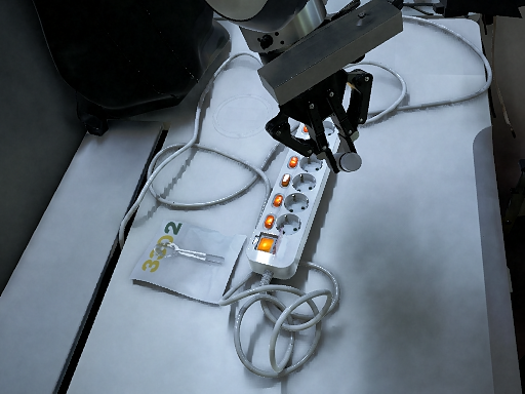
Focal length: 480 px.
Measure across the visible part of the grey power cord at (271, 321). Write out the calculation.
Real size ≈ 16.2 cm
Opposite edges: (233, 336), (339, 297)
Size in pixels = √((339 - 233)² + (336 - 297)²) = 113 px
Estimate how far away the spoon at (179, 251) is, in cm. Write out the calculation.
Real size ≈ 11.4 cm
Opposite edges: (153, 248), (222, 256)
Size in pixels = √((222 - 153)² + (256 - 248)²) = 69 px
Distance from the camera = focal length · real size / size in pixels = 480 · 11.4 / 69 = 79.3 cm
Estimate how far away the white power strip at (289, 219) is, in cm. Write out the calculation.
Real size ≈ 7.7 cm
Opposite edges: (263, 211), (310, 227)
Size in pixels = √((310 - 263)² + (227 - 211)²) = 50 px
Distance from the camera = focal length · real size / size in pixels = 480 · 7.7 / 50 = 73.9 cm
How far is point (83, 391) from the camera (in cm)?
66.3
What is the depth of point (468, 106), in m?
0.876
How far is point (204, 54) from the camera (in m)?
0.980
